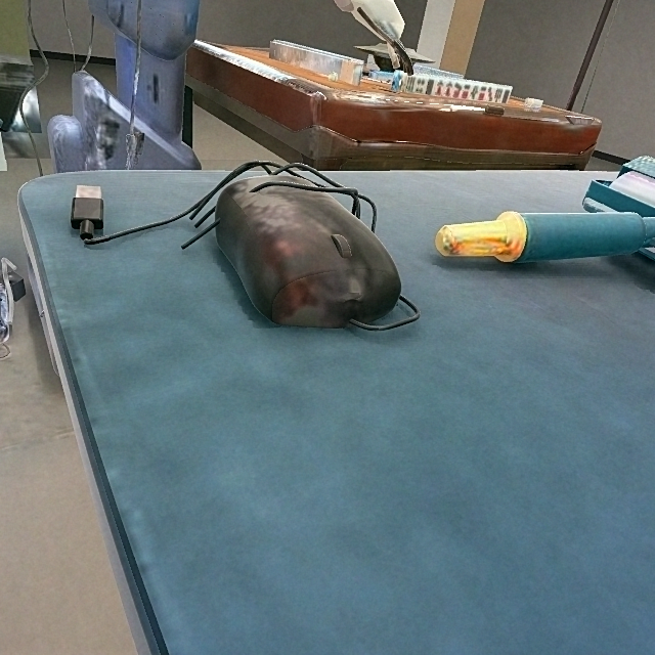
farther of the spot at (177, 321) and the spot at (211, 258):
The spot at (211, 258).
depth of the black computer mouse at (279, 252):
20 centimeters.
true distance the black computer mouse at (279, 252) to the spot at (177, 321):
5 centimeters.
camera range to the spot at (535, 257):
30 centimeters.
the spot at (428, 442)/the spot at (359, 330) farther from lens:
The spot at (359, 330).
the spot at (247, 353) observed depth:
19 centimeters.
